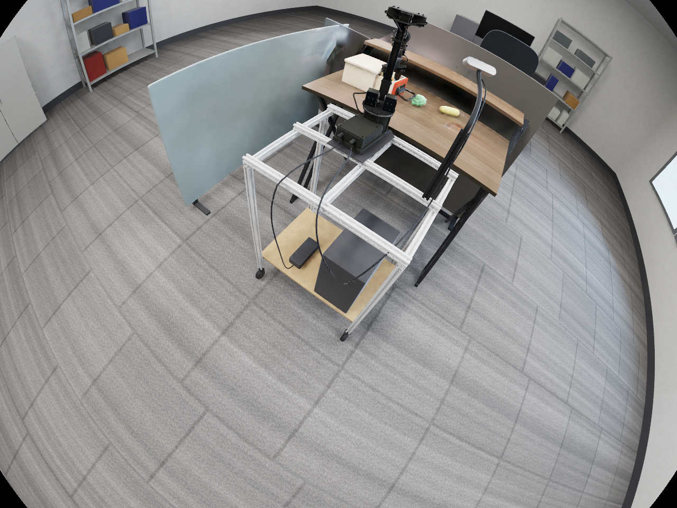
In this picture, how far from the camera is the spot at (278, 329)? -> 1.167 metres
Find which of the spot at (365, 38) and the spot at (326, 395) lies farther from the camera. -> The spot at (365, 38)
Quick one: depth of the spot at (311, 112)? -> 1.840 metres
I need to know: is the spot at (365, 228) nearer the camera than the spot at (237, 196) is? True or false? -> True
The spot at (60, 270) is how far from the camera? -> 1.031 metres
